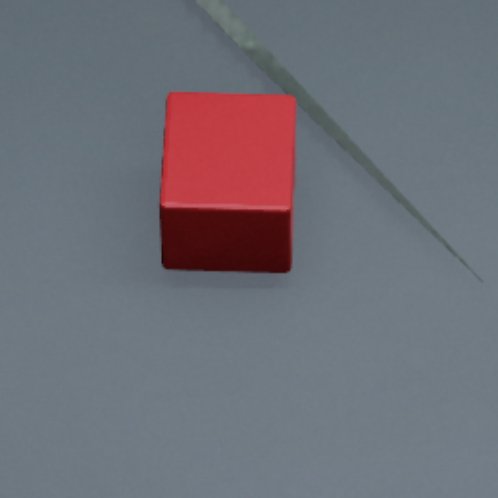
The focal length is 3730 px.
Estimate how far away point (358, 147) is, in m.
0.706
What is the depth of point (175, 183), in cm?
67.4
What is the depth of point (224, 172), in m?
0.676
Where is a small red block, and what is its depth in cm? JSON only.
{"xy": [216, 141], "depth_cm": 68.0}
